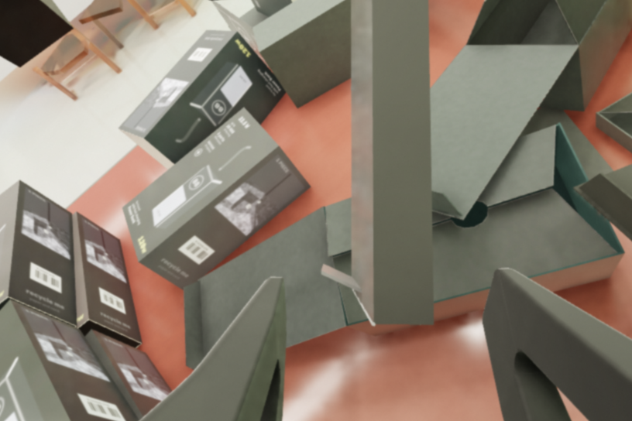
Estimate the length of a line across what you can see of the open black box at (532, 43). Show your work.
Real size ≈ 11.8 cm
Opposite edges: (480, 11), (599, 85)
Size in the image = √((599 − 480)² + (85 − 11)²) = 140 px
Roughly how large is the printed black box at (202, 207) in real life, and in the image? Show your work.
Real size ≈ 17.7 cm
Opposite edges: (138, 261), (278, 146)
Size in the image = √((278 − 138)² + (261 − 146)²) = 181 px
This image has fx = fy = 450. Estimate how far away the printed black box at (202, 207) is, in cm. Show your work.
Depth = focal length × real size ÷ size in the image = 450 × 17.7 ÷ 181 = 44.0 cm
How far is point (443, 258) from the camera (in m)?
0.30
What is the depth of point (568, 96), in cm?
37.4
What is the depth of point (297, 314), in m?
0.34
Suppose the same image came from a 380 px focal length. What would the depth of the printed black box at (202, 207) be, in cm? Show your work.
Depth = focal length × real size ÷ size in the image = 380 × 17.7 ÷ 181 = 37.2 cm
